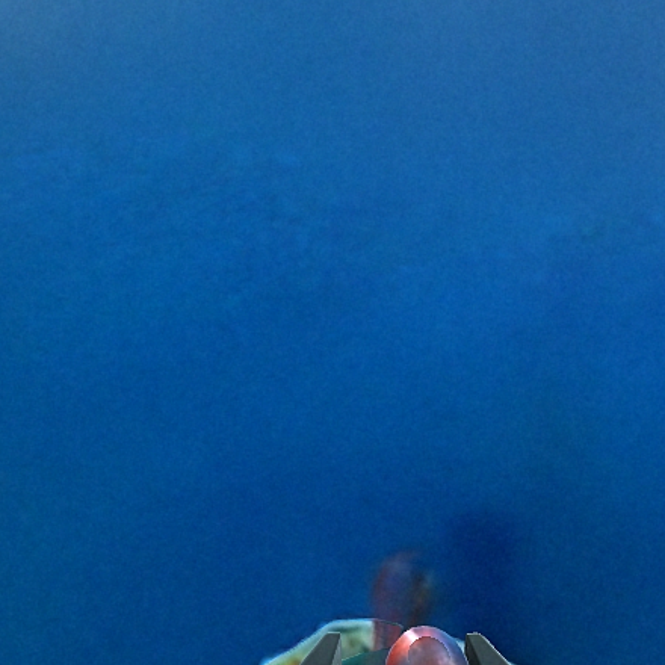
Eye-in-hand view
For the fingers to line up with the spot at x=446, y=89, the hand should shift 1.5 centimetres right.
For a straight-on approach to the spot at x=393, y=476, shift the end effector 0.2 centimetres left and 1.6 centimetres up.
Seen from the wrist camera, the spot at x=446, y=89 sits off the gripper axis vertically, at 13.6 centimetres up.
